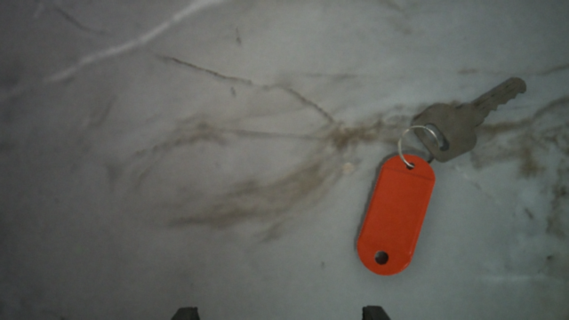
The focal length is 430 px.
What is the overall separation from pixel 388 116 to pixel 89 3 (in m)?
0.17

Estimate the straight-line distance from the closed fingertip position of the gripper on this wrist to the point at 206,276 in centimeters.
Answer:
9.2

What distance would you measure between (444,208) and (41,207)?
0.18 m

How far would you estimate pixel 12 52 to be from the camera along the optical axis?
0.23m

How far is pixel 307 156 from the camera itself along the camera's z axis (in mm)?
189

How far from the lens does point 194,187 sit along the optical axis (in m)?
0.19

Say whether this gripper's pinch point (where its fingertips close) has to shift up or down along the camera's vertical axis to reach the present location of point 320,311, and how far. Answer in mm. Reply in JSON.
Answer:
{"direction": "down", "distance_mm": 24}

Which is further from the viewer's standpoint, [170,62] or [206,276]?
[170,62]

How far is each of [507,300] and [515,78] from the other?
0.09 meters

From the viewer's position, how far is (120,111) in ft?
0.68

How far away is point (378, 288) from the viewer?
0.17 metres

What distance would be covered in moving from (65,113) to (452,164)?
181 mm

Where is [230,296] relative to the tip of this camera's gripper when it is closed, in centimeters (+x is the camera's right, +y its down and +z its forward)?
(-2.2, 2.0, 8.2)

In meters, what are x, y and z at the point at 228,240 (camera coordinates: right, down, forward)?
(-0.024, 0.034, 0.185)

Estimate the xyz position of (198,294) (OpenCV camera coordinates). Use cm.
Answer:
(-3.6, 5.6, 18.1)

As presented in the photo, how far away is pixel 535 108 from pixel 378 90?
0.07m

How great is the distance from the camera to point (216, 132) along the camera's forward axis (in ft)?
0.65

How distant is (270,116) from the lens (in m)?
0.20

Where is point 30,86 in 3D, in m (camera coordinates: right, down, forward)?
(-0.128, -0.037, 0.219)

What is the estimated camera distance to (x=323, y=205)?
0.18 meters

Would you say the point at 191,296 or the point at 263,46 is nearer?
the point at 191,296

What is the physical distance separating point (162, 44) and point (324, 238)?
0.403ft

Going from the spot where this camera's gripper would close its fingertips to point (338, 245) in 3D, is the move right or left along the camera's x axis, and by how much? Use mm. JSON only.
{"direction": "right", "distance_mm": 23}

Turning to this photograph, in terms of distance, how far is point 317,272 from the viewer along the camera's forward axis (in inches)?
6.96

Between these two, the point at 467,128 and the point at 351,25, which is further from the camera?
the point at 351,25
